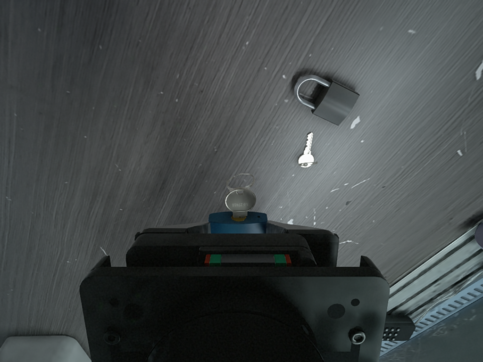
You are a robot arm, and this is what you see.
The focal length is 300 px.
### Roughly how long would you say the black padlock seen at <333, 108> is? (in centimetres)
Around 5.4 centimeters.

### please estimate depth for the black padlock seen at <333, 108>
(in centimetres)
Around 26.0 centimeters.

